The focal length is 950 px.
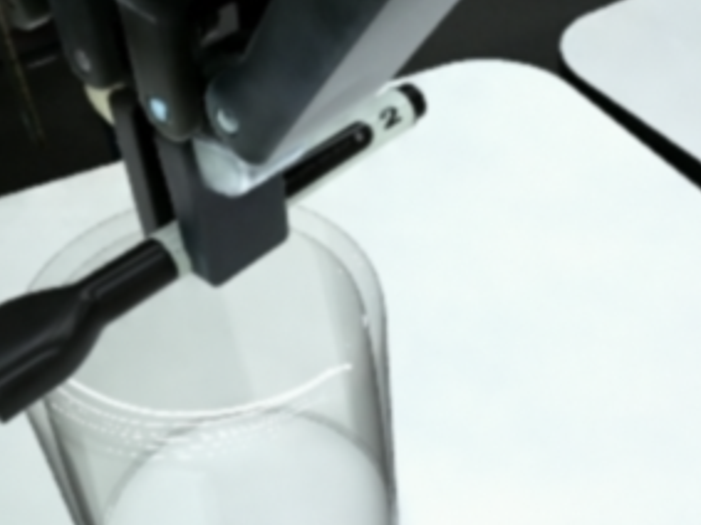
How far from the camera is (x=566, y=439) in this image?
0.28 m

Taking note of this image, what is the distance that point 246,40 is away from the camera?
0.16m

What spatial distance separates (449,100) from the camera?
40.7 centimetres

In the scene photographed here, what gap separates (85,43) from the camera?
6.51 inches

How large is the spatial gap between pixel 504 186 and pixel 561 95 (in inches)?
2.70

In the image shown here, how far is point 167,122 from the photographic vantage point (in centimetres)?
16.0

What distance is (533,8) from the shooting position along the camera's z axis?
171.1 cm

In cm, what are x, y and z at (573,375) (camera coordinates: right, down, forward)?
(7.1, 3.6, 29.4)

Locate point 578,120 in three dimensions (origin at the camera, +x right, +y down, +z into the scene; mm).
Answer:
(95, -59, 393)

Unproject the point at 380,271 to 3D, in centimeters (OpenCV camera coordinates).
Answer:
(1.1, 0.3, 33.2)

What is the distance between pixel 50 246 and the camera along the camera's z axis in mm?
349

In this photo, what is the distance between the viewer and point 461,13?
1705mm

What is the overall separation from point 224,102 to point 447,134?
0.26 m

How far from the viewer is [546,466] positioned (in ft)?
0.89
